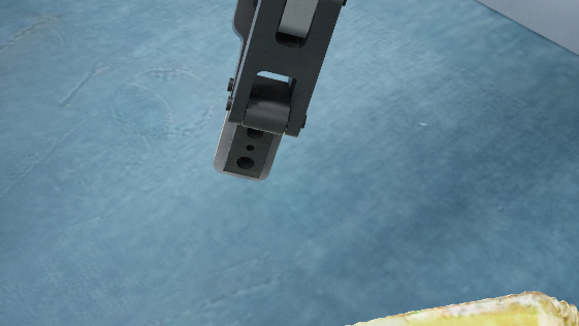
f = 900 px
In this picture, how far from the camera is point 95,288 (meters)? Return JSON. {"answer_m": 0.455}
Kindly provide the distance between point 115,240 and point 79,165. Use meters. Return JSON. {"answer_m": 0.064}
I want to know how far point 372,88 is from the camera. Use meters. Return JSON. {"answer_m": 0.566}
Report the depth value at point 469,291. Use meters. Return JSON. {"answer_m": 0.450}
